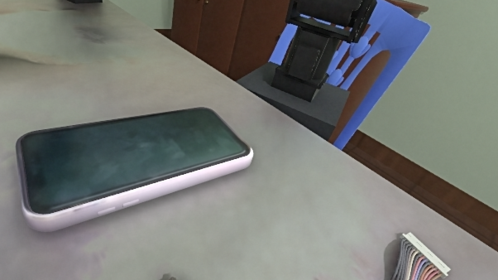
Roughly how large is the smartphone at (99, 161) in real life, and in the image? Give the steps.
True span ≈ 15.5 cm
Endpoints: (19, 188), (225, 121)
Span in pixels = √((225 - 19)² + (188 - 121)²) = 217 px
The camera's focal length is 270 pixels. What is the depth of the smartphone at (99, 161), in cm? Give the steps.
Depth = focal length × true span / span in pixels = 270 × 15.5 / 217 = 19.3 cm
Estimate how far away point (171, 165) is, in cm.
18.6
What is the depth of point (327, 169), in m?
0.239
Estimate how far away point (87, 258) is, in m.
0.136
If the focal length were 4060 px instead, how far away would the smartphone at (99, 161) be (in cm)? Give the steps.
Depth = focal length × true span / span in pixels = 4060 × 15.5 / 217 = 290.0 cm
